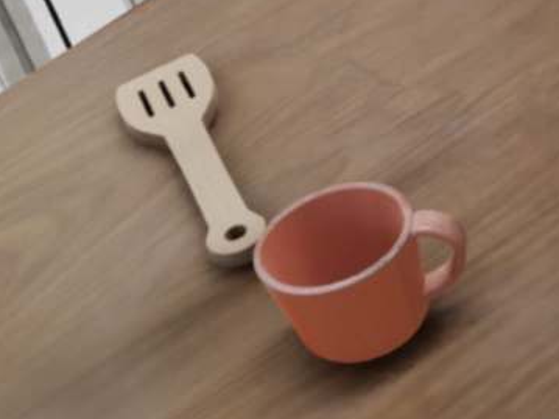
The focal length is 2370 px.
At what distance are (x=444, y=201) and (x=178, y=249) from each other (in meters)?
0.111

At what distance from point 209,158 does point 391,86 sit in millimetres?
82

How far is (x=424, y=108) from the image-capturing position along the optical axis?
96.3 cm

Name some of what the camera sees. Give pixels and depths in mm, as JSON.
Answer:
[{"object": "orange red cup", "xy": [348, 254], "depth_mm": 877}, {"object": "wooden spatula", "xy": [206, 176], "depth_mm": 960}]

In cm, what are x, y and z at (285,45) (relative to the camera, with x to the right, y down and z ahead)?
(0.3, -7.1, 103.6)

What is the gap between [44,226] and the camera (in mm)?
989

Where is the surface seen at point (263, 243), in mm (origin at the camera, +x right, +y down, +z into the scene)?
(-6, 12, 853)

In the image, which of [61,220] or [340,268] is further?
[61,220]

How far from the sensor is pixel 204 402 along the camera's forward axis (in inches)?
34.01

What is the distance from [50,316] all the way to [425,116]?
0.171 meters

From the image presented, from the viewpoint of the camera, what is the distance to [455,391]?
0.823 meters

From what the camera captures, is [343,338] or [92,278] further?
[92,278]

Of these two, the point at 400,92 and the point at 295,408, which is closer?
the point at 295,408

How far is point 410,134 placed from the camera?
3.124 feet

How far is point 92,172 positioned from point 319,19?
0.406 ft

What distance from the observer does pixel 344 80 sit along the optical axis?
999mm

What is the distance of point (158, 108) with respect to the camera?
1013mm

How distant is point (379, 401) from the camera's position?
2.731 feet
